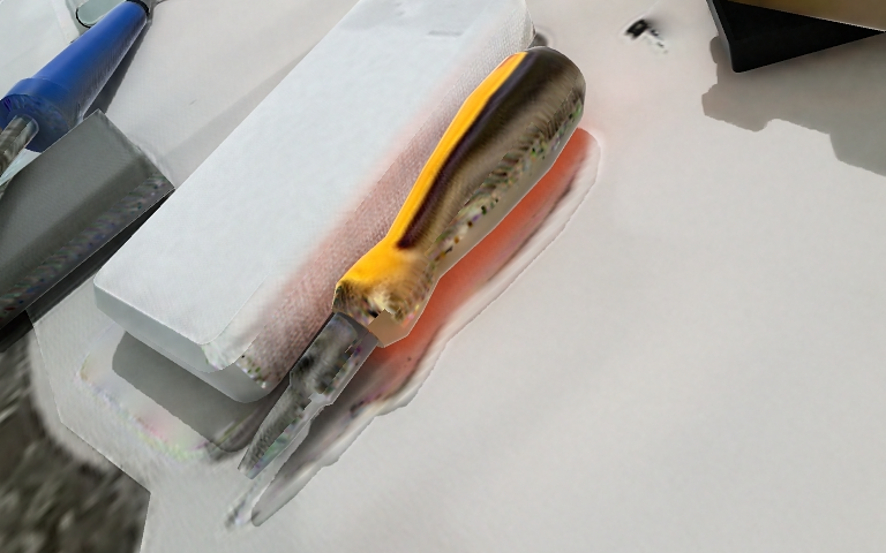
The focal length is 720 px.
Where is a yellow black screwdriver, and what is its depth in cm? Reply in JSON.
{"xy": [427, 228], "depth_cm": 14.8}
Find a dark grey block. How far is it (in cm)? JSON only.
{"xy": [98, 194], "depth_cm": 22.6}
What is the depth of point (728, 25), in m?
0.16
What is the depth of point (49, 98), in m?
0.27
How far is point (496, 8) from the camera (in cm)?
19.6
